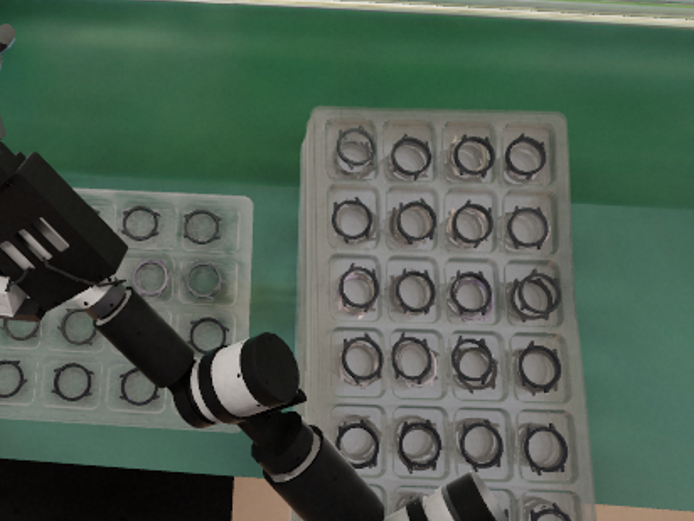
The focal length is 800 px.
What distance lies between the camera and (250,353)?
2.336 ft

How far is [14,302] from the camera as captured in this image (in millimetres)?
701

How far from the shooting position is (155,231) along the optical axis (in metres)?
1.114

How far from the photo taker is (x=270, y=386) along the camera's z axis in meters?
0.712

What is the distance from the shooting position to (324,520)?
0.794 meters

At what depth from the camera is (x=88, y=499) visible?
1.370 metres

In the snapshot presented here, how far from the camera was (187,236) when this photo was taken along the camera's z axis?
111.9 cm

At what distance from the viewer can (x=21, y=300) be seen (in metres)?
0.714

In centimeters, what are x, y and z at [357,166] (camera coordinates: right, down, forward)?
(0.6, -12.4, 104.9)

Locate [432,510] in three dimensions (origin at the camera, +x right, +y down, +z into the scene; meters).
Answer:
(0.075, 0.244, 0.844)

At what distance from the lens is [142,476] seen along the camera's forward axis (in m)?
1.393
